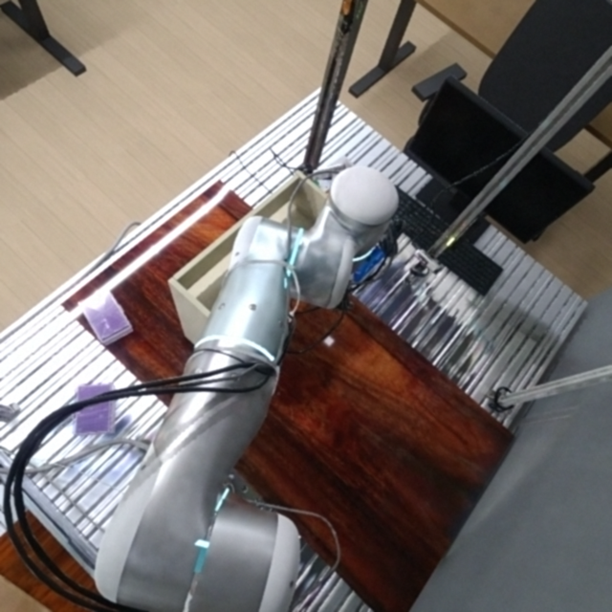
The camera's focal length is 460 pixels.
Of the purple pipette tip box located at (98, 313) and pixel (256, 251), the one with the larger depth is the purple pipette tip box located at (98, 313).
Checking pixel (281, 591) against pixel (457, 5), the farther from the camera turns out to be pixel (457, 5).
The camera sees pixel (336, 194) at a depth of 0.644m.
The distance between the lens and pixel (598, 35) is 1.594m.
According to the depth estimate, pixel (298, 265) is 0.614m from the camera.
